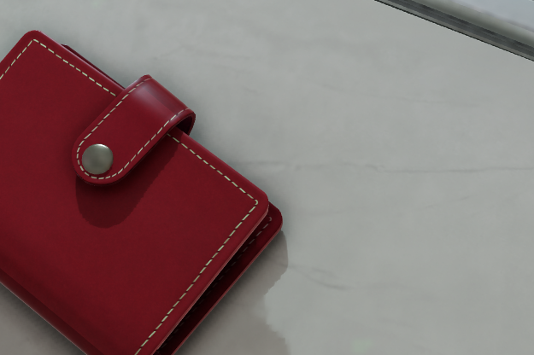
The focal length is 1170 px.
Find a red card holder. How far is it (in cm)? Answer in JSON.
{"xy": [102, 164], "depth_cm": 36.3}
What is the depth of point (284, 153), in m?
0.379
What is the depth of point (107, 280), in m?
0.358
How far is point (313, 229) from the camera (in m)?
0.370
